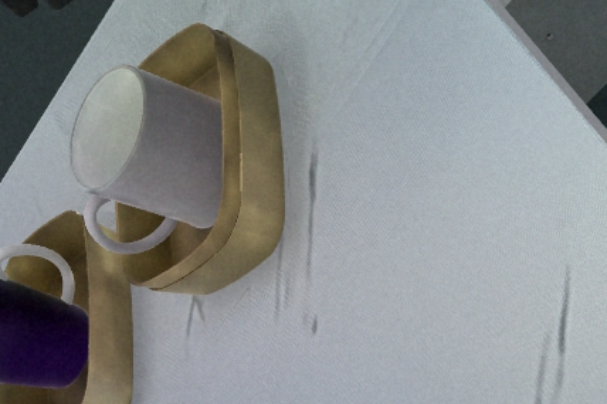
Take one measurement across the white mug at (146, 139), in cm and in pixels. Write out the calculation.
Actual span ≈ 12.2 cm
Opposite edges: (146, 70), (146, 250)
Apparent span = 250 - 70 = 180 px
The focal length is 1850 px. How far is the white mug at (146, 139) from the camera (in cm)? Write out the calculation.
Depth = focal length · actual span / apparent span = 1850 · 12.2 / 180 = 125.4 cm
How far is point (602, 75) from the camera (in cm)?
197.7
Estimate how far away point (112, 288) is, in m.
1.288
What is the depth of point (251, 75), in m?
1.214
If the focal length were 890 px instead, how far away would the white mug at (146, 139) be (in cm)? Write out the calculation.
Depth = focal length · actual span / apparent span = 890 · 12.2 / 180 = 60.3 cm
